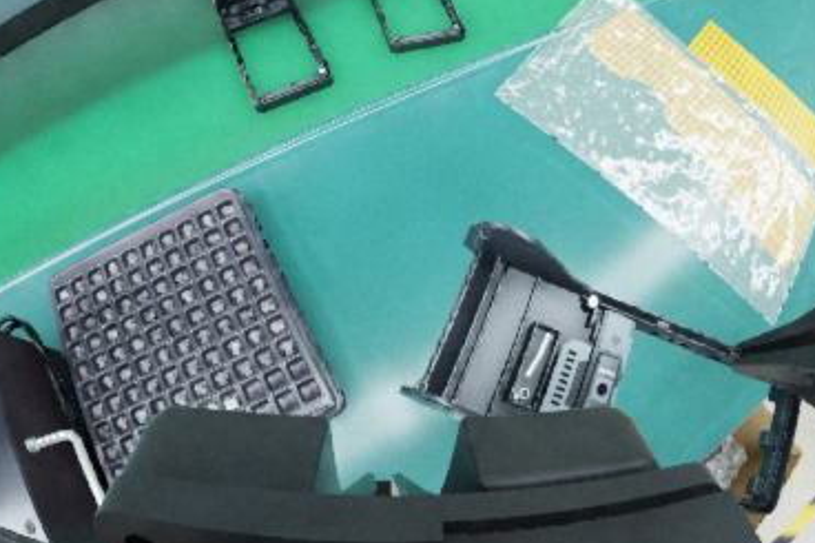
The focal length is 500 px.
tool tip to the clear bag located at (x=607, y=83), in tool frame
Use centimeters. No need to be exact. The displacement from the fingertips to the clear bag located at (x=607, y=83) in the end-effector frame is 19 cm to the right, 10 cm up and 30 cm forward.
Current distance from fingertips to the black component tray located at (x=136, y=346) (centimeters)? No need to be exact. The distance separating the black component tray located at (x=136, y=346) from the fingertips is 20 cm.
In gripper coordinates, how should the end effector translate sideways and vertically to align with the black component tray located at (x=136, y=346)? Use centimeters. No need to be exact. The alignment correction needed for the black component tray located at (x=136, y=346) in the end effector's frame is 15 cm to the left and 4 cm down.
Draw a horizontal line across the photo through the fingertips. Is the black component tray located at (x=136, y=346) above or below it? In the photo, the black component tray located at (x=136, y=346) is above the fingertips.
